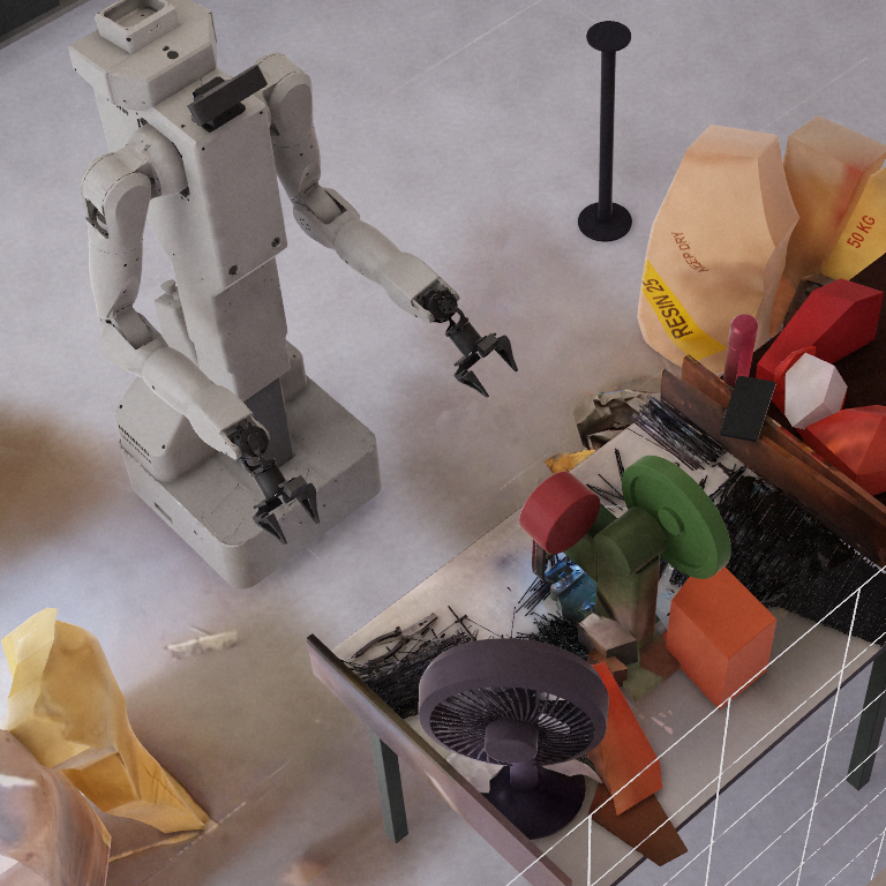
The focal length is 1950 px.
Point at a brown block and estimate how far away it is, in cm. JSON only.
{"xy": [647, 809], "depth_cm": 374.5}
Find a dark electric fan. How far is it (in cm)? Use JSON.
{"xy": [460, 700], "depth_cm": 349.0}
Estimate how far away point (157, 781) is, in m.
4.463
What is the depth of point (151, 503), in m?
5.089
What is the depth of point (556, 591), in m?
4.033
